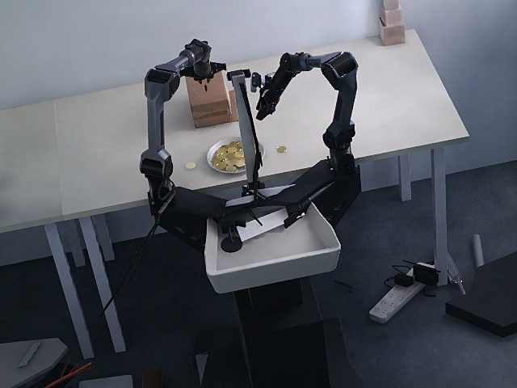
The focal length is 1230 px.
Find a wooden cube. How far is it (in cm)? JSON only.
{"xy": [396, 14], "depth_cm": 456.0}
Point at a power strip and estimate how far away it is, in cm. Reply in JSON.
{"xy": [403, 290], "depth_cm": 464.6}
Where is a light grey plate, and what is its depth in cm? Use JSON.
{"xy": [211, 151], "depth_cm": 423.8}
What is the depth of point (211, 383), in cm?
440.6
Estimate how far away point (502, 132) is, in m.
5.103
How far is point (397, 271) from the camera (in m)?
4.776
